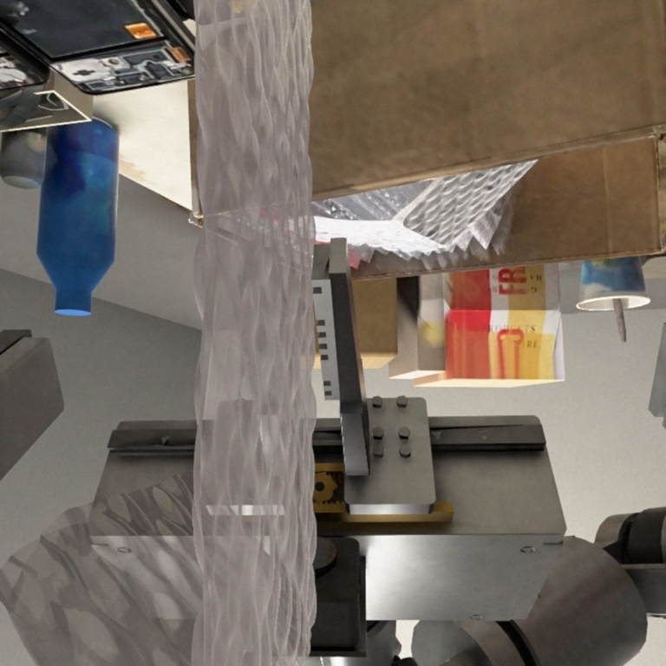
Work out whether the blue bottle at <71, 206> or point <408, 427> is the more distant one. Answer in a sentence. Ranking the blue bottle at <71, 206> and point <408, 427> by depth, the farther comes out as the blue bottle at <71, 206>.
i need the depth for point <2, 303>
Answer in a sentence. The distance between the lens and point <2, 303> is 914 millimetres.
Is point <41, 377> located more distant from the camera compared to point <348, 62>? No.
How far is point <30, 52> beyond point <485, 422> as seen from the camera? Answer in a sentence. In this image, point <30, 52> is behind point <485, 422> by roughly 86 millimetres.
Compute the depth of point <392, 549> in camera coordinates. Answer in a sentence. The distance between the lens and point <392, 549> is 190 millimetres.
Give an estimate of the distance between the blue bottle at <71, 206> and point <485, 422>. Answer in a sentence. The real-world distance between the blue bottle at <71, 206> and point <485, 422> is approximately 336 millimetres.
